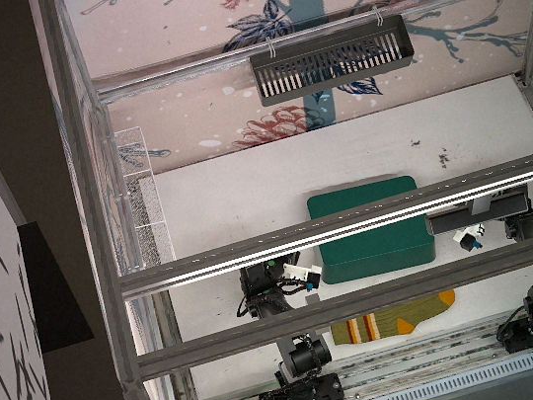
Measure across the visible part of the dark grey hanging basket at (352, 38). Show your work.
True size ≈ 40.5 cm
Opposite edges: (252, 76), (407, 31)
Size in the image = √((407 − 252)² + (76 − 31)²) = 161 px
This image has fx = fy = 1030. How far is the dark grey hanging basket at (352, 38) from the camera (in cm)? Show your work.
Depth = focal length × true size ÷ size in the image = 1030 × 40.5 ÷ 161 = 259.1 cm
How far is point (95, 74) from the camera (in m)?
2.59
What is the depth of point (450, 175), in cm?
280.1
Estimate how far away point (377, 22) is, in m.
2.57
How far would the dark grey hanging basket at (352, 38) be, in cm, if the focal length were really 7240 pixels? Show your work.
Depth = focal length × true size ÷ size in the image = 7240 × 40.5 ÷ 161 = 1821.2 cm
